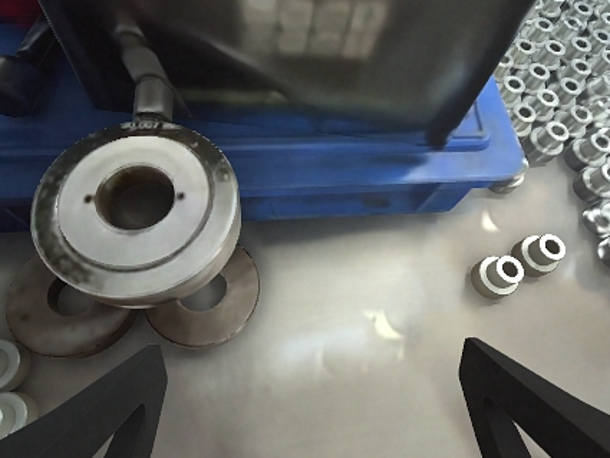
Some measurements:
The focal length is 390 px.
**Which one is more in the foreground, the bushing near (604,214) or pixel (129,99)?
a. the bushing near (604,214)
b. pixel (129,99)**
b.

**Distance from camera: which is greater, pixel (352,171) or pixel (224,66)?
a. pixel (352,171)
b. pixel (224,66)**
a.

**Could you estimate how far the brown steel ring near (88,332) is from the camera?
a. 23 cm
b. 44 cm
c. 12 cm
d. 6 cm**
a.

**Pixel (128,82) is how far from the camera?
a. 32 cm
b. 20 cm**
b.

